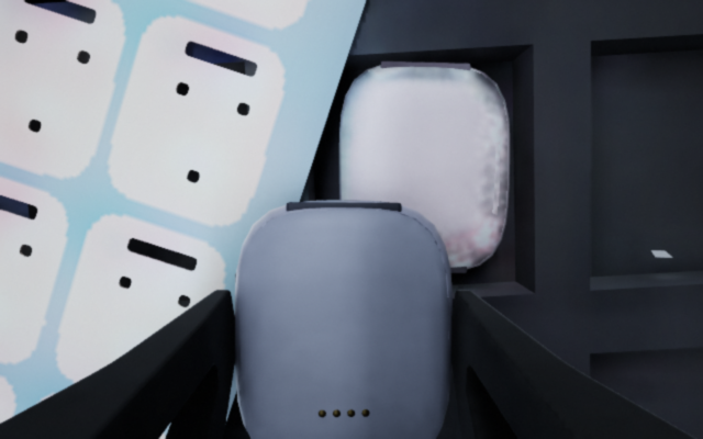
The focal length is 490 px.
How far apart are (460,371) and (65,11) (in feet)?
0.400

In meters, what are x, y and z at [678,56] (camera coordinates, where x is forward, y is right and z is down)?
(0.135, 0.090, -0.045)

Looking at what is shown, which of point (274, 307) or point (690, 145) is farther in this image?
point (690, 145)

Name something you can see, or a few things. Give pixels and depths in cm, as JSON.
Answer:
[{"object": "grey rounded square block", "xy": [341, 370], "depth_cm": 9.4}]

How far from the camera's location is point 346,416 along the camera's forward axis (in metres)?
0.095

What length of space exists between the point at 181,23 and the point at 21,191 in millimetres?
56

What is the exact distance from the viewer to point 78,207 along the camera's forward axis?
11.9 centimetres

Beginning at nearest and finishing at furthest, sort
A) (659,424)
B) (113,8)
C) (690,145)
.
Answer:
(659,424) < (113,8) < (690,145)

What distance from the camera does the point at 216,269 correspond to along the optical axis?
120 mm

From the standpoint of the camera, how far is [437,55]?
12.4cm

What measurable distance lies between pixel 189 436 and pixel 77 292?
5.8 centimetres

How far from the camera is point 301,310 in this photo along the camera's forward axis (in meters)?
0.094

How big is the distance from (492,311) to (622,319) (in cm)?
6.2

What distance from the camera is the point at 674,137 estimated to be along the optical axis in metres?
0.137

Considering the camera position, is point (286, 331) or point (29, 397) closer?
point (286, 331)

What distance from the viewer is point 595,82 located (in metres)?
0.135

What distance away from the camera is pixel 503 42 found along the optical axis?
11.9 centimetres

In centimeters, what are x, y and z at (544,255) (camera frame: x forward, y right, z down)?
(12.3, 4.9, 0.9)
